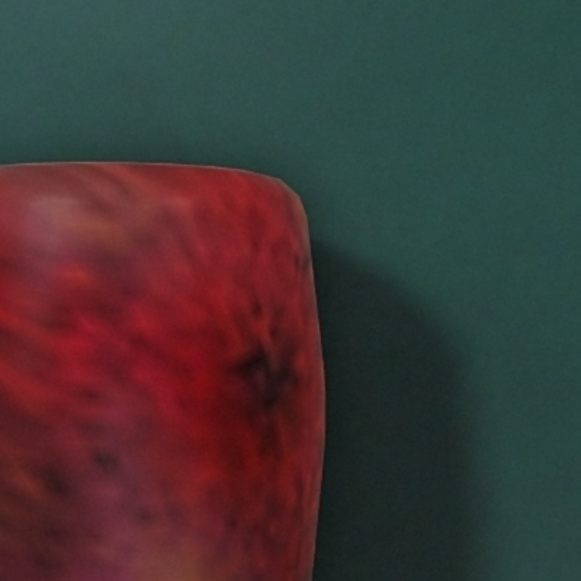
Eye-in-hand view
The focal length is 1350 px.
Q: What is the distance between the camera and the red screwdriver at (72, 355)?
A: 8.0 centimeters
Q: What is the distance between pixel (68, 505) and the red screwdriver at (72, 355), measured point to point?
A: 0.9 centimeters
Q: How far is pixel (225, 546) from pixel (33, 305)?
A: 1.9 centimeters
